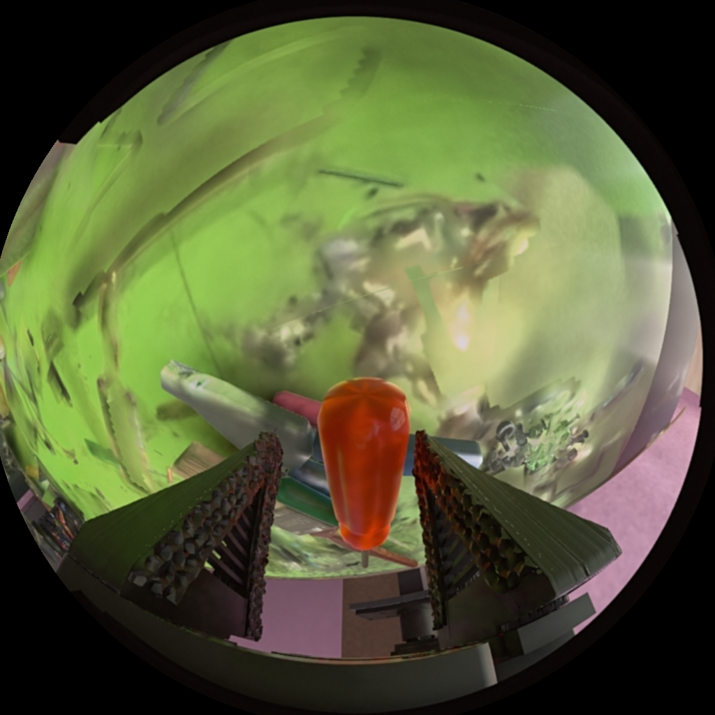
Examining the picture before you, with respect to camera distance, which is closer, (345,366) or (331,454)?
(331,454)

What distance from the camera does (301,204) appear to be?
10.7cm

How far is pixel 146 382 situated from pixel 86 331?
3.28 inches

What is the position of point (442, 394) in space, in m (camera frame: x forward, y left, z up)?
(0.142, -0.049, -0.021)

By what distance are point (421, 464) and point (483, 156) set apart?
15.4cm

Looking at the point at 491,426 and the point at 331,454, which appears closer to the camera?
the point at 331,454

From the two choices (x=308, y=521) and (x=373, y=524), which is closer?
(x=373, y=524)

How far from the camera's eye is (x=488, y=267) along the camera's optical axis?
118 mm

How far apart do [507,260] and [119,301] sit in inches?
9.72

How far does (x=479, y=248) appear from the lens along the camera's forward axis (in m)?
0.12

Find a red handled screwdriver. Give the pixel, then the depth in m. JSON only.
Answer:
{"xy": [359, 482], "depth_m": 0.079}

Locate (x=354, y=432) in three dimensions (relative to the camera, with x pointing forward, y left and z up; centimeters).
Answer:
(7.0, 0.1, -2.1)

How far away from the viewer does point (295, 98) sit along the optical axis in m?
0.08

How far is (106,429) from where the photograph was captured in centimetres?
15.7

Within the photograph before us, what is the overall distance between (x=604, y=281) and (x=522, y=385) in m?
0.10

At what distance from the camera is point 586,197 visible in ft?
0.32

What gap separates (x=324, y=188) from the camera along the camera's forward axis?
0.344 ft

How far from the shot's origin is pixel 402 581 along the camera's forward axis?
0.31m
